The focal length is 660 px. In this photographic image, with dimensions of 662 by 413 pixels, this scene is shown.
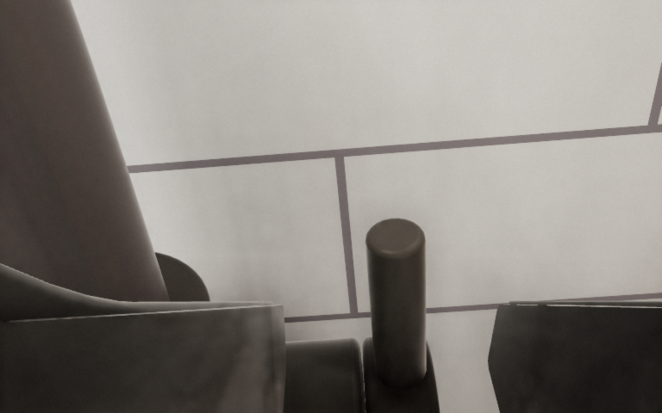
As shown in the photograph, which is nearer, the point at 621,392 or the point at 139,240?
the point at 621,392

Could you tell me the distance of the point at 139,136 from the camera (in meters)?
0.105

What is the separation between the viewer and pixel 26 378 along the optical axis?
1.9 cm

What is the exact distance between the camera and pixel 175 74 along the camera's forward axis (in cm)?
9.9

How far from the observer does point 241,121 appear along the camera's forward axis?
10.4 centimetres

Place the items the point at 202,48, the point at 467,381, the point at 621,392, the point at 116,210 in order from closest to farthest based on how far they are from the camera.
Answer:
the point at 621,392 < the point at 116,210 < the point at 202,48 < the point at 467,381

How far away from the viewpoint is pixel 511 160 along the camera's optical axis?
10.8 cm

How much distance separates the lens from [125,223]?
0.258ft

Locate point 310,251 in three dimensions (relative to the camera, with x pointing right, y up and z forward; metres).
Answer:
(-0.004, -0.008, 0.120)

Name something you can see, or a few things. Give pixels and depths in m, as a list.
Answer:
- tap lever (400, 330): 0.088 m

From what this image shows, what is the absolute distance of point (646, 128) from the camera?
0.105 m

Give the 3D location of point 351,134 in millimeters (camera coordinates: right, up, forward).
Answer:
(3, 11, 105)

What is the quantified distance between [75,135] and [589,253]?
91mm

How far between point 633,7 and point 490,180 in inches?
1.32

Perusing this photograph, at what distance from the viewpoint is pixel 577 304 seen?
6.4 centimetres

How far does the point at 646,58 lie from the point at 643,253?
3.9 centimetres

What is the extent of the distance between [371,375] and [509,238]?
3.8cm

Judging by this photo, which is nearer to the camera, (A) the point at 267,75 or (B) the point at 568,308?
(B) the point at 568,308
